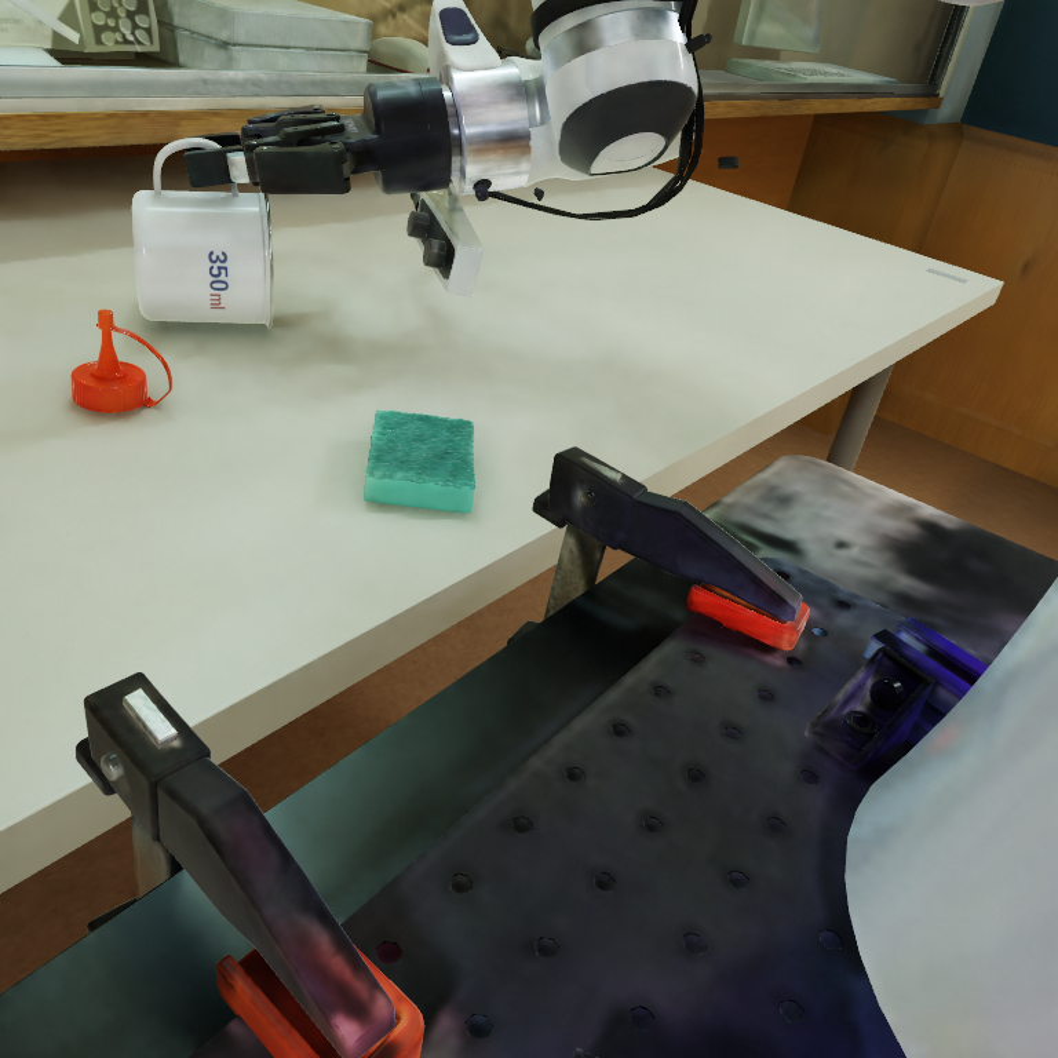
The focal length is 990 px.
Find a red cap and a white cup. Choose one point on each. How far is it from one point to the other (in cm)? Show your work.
Red cap: pixel (130, 390), depth ≈ 58.2 cm
White cup: pixel (183, 239), depth ≈ 65.6 cm
Offset across the image ≈ 11.0 cm
Depth offset = 65.6 - 58.2 = 7.4 cm
Distance = sqrt(offset across the image^2 + depth offset^2) = sqrt(11.0^2 + 7.4^2) = 13.3 cm
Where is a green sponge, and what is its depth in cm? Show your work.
Pixel: (434, 480)
Edge pixels: (369, 455), (473, 466)
Span in pixels = sqrt((473 - 369)^2 + (466 - 455)^2) = 105 px
Real span ≈ 5.9 cm
Depth = focal length * real span / span in pixels = 990 * 5.9 / 105 = 55.6 cm
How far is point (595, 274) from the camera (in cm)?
100.4
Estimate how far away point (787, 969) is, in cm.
23.3
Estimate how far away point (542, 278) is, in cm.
95.9
